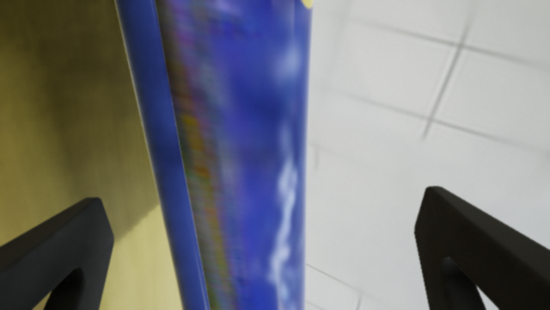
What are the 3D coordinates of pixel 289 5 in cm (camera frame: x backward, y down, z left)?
(-7.9, -3.0, -0.3)

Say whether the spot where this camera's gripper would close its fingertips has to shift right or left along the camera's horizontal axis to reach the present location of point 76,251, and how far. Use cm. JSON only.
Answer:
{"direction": "left", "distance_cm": 3.5}

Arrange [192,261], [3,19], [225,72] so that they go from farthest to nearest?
[3,19] → [192,261] → [225,72]

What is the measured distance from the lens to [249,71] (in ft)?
0.28

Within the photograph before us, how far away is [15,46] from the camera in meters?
0.15

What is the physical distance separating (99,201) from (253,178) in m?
0.04

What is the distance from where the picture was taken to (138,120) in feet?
0.76

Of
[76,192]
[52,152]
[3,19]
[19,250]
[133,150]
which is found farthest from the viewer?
[133,150]

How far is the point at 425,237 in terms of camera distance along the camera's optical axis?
0.279ft

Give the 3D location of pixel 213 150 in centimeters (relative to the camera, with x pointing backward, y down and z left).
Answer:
(-9.6, -0.1, 1.5)

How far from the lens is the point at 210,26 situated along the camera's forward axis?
0.08m

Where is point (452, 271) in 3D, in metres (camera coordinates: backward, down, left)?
(-0.077, 0.023, -0.035)

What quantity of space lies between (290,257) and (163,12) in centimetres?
8.1

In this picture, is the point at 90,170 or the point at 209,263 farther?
the point at 90,170

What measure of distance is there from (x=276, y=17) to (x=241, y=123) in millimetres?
25

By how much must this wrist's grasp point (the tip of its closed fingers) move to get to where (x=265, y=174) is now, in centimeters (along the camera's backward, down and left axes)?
(-1.2, -0.8, -0.1)

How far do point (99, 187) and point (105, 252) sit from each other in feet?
0.47

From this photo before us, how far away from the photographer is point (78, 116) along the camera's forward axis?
0.623 feet

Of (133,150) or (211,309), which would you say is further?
(133,150)

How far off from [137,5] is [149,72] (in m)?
0.01

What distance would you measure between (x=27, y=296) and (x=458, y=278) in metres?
0.08

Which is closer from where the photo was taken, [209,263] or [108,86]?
[209,263]

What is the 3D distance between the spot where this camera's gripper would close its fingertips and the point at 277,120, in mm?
22

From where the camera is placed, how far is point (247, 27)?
0.08 m

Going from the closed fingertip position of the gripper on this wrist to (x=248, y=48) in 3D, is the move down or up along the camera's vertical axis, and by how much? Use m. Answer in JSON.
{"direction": "up", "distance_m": 0.035}

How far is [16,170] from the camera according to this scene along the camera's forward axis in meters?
0.17

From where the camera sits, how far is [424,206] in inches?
3.38
